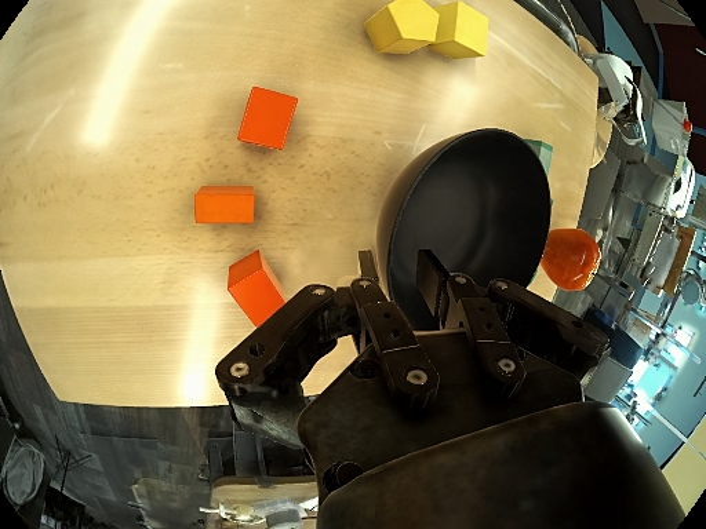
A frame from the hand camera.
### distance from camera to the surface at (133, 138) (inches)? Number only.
5.5

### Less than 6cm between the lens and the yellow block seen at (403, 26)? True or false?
False

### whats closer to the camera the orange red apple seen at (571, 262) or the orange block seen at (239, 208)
orange block

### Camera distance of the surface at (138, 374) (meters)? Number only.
0.203

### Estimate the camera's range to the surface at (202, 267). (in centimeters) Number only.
19.3

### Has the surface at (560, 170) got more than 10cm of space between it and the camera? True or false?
True

